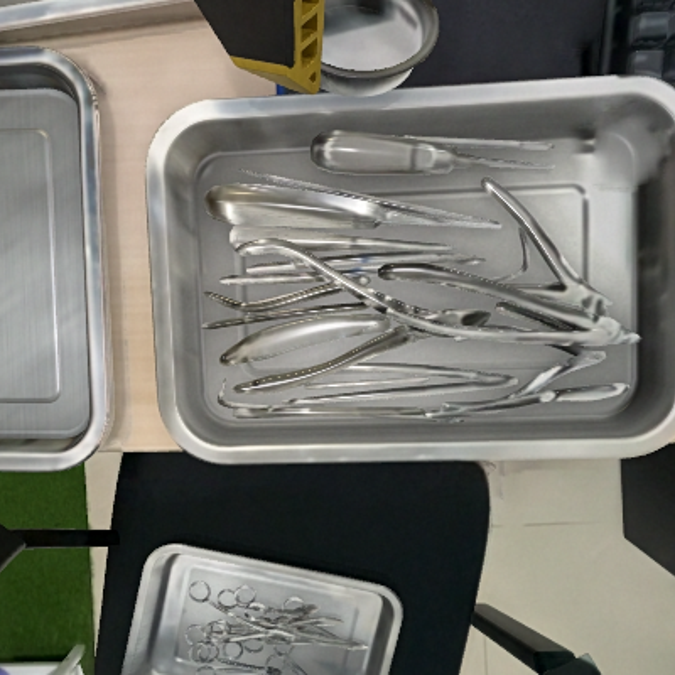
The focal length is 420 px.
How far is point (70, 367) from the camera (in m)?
0.280
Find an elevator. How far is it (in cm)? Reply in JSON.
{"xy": [350, 213], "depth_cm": 24.9}
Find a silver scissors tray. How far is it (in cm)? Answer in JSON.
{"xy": [272, 584], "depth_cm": 53.6}
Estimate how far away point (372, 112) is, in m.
0.242
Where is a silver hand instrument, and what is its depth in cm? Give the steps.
Position in the image: (586, 395)
Edges: (423, 414), (629, 387)
Size in pixels = sqrt((629 - 423)^2 + (414 - 387)^2) = 208 px
Real size ≈ 13.0 cm
Distance = focal length * real size / size in pixels = 420 * 13.0 / 208 = 26.2 cm
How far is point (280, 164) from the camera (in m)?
0.268
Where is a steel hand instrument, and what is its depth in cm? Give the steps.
Position in the image: (431, 211)
Edges: (248, 174), (482, 222)
Size in pixels = sqrt((482 - 248)^2 + (222 - 174)^2) = 239 px
Real size ≈ 15.0 cm
Distance = focal length * real size / size in pixels = 420 * 15.0 / 239 = 26.4 cm
